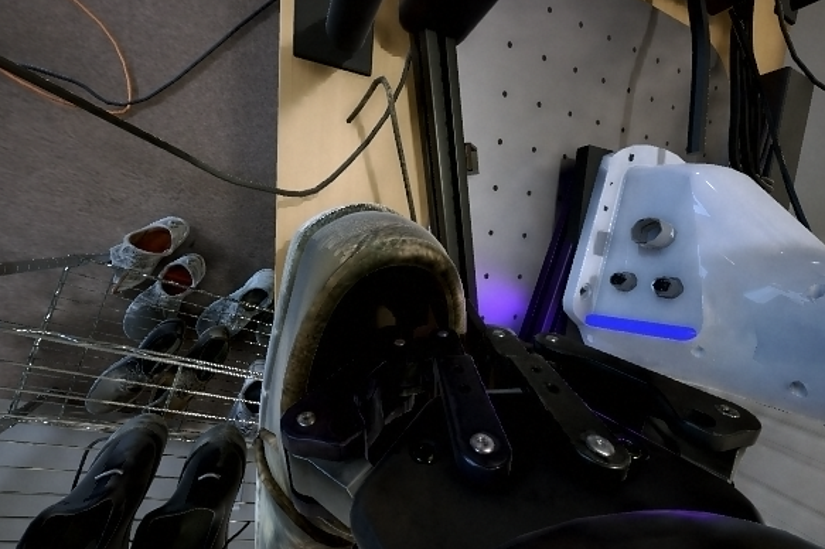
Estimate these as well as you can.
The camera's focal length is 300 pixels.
Only counting the approach direction, the black shoe at (214,470) is forward of the fingertip plane by 11.4 cm.
Aligning the claw with the black shoe at (214,470) in the gripper's frame takes 23.6 cm left and 24.8 cm down.
